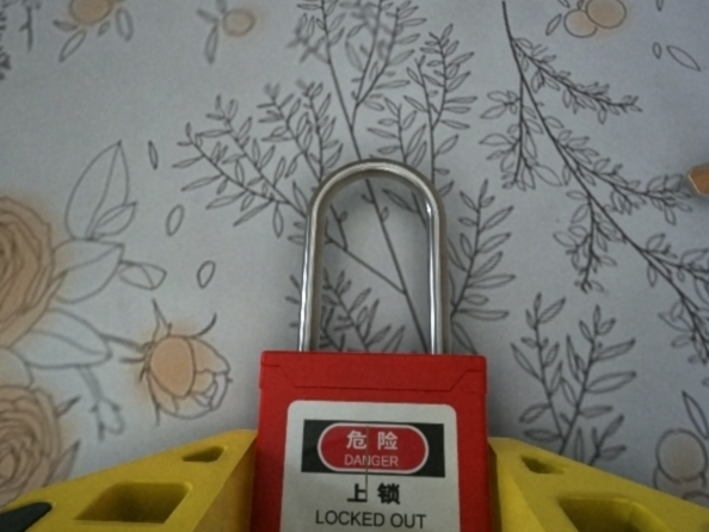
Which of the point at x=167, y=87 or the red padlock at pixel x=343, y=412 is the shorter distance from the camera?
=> red padlock at pixel x=343, y=412
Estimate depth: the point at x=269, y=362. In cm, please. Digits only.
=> 8.8
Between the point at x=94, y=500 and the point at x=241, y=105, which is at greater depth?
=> point at x=241, y=105
